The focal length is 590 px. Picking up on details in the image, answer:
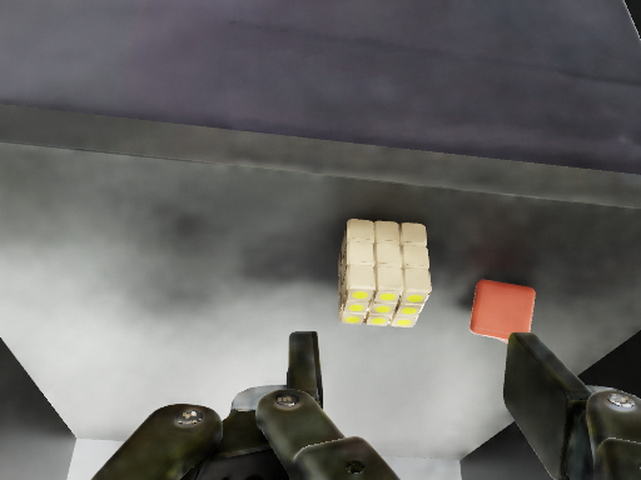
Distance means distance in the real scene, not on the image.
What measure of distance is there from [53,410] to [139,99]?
0.301 m

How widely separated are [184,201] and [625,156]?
184mm

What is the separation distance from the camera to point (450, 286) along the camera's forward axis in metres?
0.272

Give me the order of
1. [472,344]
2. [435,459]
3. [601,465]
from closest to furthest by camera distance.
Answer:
[601,465]
[472,344]
[435,459]

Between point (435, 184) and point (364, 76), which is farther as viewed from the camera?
point (364, 76)

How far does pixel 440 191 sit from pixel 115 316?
184 mm

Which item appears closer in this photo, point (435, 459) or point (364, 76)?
point (364, 76)

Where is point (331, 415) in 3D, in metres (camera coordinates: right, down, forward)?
(0.008, 0.130, 0.437)

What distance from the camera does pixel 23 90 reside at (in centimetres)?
22.5

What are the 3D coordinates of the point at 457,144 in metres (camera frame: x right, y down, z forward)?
(0.056, -0.039, 0.242)

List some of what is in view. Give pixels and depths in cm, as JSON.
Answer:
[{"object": "puzzle cube", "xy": [371, 275], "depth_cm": 21.4}]

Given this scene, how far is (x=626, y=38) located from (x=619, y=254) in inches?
4.89

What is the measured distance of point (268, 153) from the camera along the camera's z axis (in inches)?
8.24

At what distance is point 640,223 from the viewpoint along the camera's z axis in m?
0.228

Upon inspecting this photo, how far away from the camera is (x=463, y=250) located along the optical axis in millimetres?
246

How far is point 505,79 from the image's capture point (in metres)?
0.268

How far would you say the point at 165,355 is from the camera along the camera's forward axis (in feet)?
1.142

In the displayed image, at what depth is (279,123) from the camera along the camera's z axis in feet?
0.768
